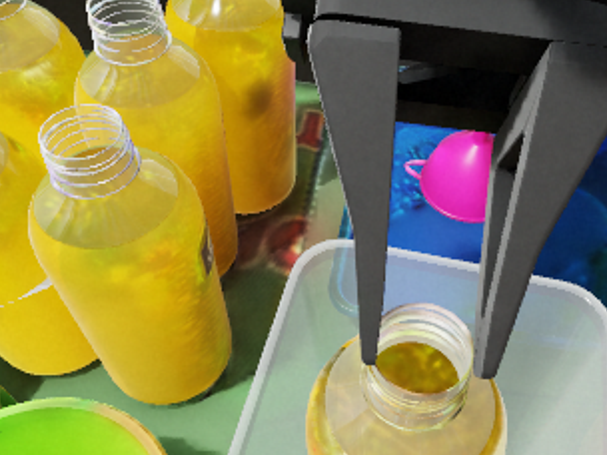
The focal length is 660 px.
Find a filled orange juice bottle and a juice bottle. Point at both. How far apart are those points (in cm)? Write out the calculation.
Filled orange juice bottle: pixel (434, 450), depth ≈ 17.2 cm
Juice bottle: pixel (124, 196), depth ≈ 22.7 cm
Gap in the image plane ≈ 12.5 cm
Depth gap = 22.7 − 17.2 = 5.5 cm
Straight-line distance = √(gap in the image plane² + depth gap²) = √(12.5² + 5.5²) = 13.7 cm
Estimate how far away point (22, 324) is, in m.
0.286
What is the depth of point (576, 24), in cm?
14.3
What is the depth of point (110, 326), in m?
0.257
